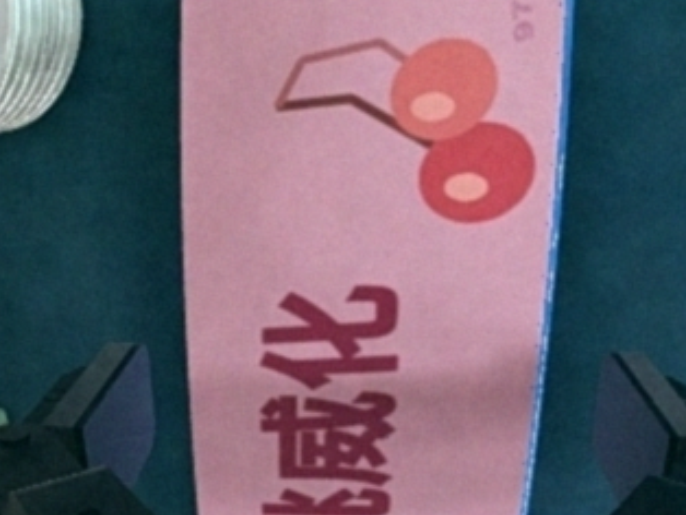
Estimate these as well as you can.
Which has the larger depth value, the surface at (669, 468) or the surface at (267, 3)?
the surface at (267, 3)
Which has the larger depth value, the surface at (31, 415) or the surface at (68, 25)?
the surface at (68, 25)
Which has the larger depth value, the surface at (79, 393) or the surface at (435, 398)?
the surface at (435, 398)
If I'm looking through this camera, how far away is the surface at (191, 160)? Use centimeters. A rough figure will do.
approximately 18 centimetres
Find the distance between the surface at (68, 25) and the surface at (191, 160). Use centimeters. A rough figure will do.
approximately 8 centimetres
